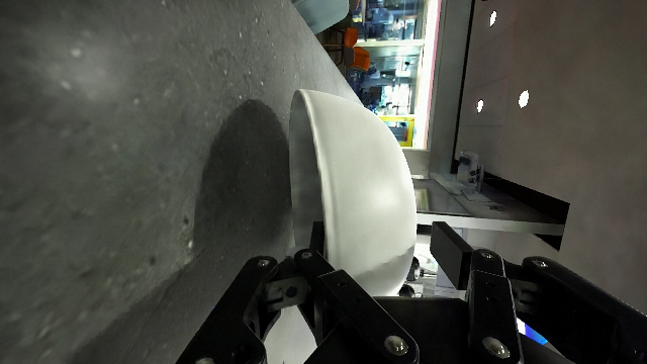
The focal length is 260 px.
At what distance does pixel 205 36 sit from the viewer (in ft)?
0.430

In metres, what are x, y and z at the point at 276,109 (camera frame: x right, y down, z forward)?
(-0.041, -0.063, 0.228)

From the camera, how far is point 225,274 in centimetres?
16.2

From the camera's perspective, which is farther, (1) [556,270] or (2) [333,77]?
(2) [333,77]

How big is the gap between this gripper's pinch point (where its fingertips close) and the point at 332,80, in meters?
0.387

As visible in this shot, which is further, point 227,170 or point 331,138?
point 227,170

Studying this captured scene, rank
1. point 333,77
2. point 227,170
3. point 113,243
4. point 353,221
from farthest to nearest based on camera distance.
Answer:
point 333,77
point 227,170
point 353,221
point 113,243

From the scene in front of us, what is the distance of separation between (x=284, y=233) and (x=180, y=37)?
0.194 m

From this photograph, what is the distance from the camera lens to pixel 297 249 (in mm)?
133

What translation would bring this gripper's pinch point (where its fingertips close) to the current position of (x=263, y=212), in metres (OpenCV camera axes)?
(-0.084, -0.007, 0.044)

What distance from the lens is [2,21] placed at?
0.199 feet

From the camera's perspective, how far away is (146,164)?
3.98 inches

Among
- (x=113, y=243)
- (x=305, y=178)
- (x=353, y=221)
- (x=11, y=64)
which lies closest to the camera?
(x=11, y=64)

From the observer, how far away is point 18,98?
0.064m

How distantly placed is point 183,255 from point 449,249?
0.134m

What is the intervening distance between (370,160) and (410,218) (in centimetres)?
3.9

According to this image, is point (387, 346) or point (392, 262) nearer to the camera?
point (387, 346)

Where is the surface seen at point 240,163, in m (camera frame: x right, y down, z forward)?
(-0.055, -0.012, 0.172)

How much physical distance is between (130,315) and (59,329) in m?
0.024

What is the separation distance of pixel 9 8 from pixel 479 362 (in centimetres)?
14.3

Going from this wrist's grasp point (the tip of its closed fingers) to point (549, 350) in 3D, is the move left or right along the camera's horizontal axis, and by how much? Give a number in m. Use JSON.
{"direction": "right", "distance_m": 0.029}

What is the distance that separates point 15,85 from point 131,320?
0.276ft

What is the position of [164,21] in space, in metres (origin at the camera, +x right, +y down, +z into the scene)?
(-0.065, -0.065, 0.106)

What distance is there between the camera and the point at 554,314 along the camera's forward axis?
0.110 meters

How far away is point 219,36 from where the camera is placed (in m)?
0.142

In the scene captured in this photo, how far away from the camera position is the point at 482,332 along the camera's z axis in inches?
2.80

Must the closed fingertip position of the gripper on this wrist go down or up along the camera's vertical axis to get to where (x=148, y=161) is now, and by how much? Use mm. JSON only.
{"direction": "up", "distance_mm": 40}
